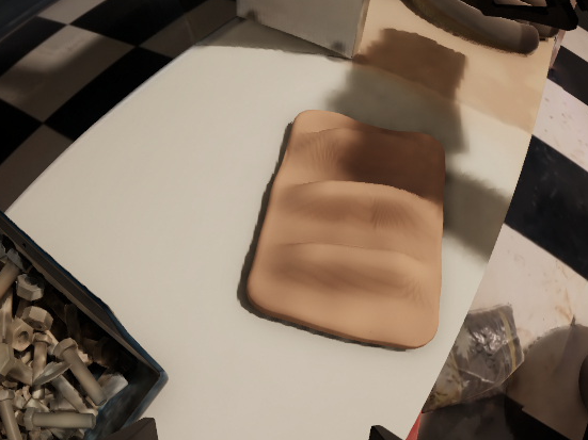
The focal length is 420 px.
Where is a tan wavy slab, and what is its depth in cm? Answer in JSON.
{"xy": [355, 179], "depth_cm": 24.9}
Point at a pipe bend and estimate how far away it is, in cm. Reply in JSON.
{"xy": [451, 17], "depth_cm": 34.2}
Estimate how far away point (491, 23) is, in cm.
33.1
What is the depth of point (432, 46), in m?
0.339
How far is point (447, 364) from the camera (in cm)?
78.0
